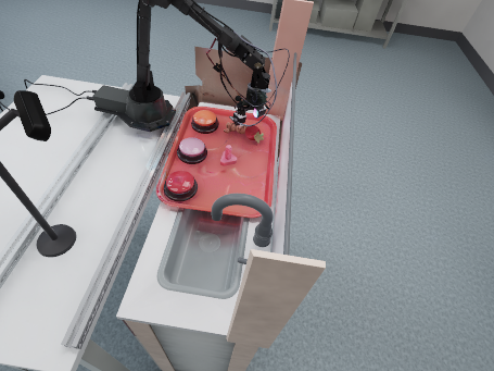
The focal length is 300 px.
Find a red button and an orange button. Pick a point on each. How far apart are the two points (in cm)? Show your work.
Red button: pixel (180, 182), depth ≈ 76.0 cm
Orange button: pixel (200, 120), depth ≈ 92.7 cm
Difference across the image ≈ 19.0 cm
Depth difference = 92.7 - 76.0 = 16.7 cm
Straight-line distance = √(difference across the image² + depth difference²) = √(19.0² + 16.7²) = 25.3 cm
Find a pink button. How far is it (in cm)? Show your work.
Pixel: (191, 147)
Opposite edges: (176, 151), (207, 151)
Apparent size = 207 - 176 = 31 px
Actual size ≈ 8.4 cm
Depth = focal length × actual size / apparent size = 300 × 8.4 / 31 = 81.3 cm
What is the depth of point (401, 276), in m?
1.499
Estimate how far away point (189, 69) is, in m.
2.549
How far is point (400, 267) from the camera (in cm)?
153.3
